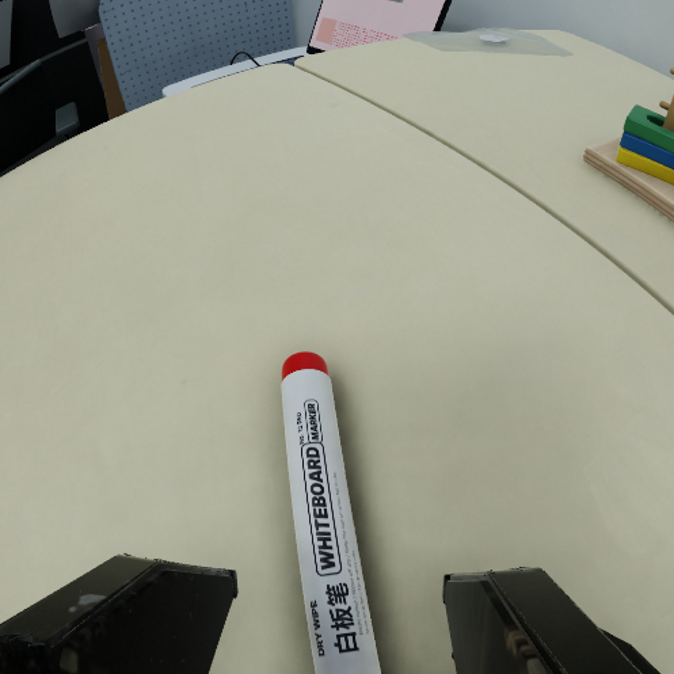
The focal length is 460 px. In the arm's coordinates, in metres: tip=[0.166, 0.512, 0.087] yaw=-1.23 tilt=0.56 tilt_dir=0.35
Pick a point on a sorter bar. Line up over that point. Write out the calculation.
Sorter bar: at (650, 128)
Where the gripper would land: (344, 596)
Error right in the image ~ 0.147 m
Error up in the image ~ 0.197 m
Image right, in the arm's axes = (cos(yaw), sin(yaw)) = (cos(-1.23), sin(-1.23)) = (0.334, -0.942)
Image up, in the arm's axes = (-sin(yaw), cos(yaw)) = (0.942, 0.334)
Move = error right * image right + error up * image up = 0.147 * (0.334, -0.942) + 0.197 * (0.942, 0.334) = (0.235, -0.073) m
Goal = tip + move = (0.166, 0.512) + (0.235, -0.073) = (0.401, 0.439) m
Length of the move = sqrt(0.235**2 + (-0.073)**2) = 0.246 m
Lined up already (within 0.02 m)? 0.246 >= 0.02, so no
